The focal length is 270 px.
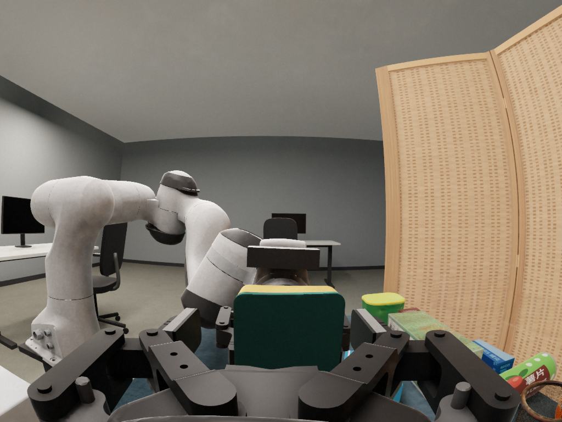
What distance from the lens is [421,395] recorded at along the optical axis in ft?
1.167

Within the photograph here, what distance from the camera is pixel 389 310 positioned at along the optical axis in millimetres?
722

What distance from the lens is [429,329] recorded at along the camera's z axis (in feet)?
1.477

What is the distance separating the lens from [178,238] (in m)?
0.731

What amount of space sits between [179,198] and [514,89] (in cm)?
124.2

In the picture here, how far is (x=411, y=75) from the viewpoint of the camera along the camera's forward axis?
38.30 inches

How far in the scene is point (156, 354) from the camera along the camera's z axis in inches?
2.78

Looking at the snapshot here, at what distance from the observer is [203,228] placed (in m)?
0.586

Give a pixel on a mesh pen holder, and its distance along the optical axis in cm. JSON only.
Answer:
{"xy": [523, 393], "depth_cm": 17.4}

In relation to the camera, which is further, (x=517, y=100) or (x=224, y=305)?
(x=517, y=100)

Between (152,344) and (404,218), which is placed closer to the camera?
(152,344)

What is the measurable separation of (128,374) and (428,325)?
567 millimetres

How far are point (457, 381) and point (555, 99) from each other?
3.453 ft

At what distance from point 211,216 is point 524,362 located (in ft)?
2.330

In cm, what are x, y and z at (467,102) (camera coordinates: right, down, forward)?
(74.9, -43.4, 83.5)

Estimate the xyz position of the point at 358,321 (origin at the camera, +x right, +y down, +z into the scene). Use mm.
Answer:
(40, 56, 125)

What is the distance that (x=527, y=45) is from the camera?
0.555 m

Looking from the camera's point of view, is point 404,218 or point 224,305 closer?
point 224,305
